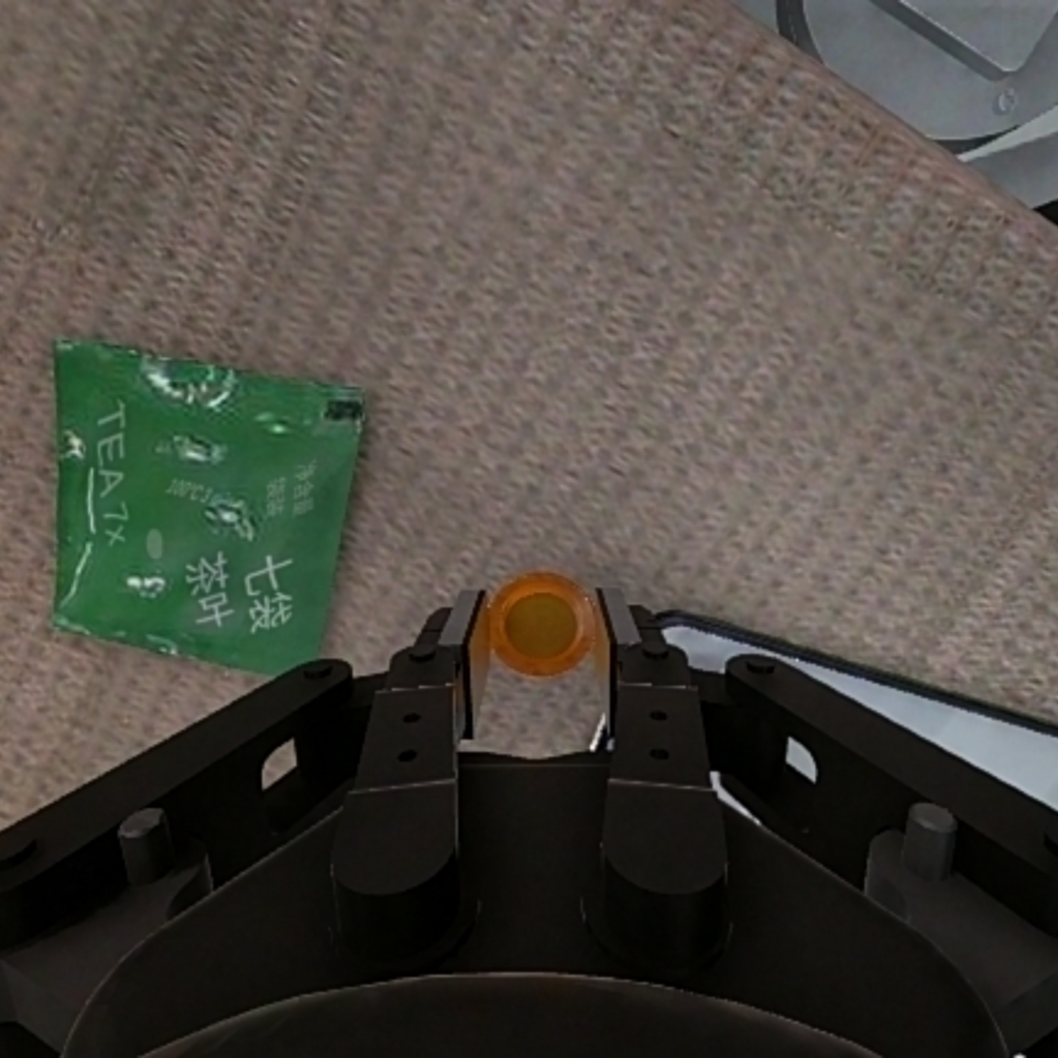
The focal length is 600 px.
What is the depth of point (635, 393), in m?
0.18
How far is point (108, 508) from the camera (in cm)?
18.7
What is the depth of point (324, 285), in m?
0.18
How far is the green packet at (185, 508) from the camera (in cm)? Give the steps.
True span ~ 9.8 cm
Edges: (161, 653), (210, 365)
Span in the image = sqrt((210 - 161)**2 + (653 - 365)**2) = 292 px
Distance from the camera = focal length * true span / span in the image = 600 * 9.8 / 292 = 20.1 cm
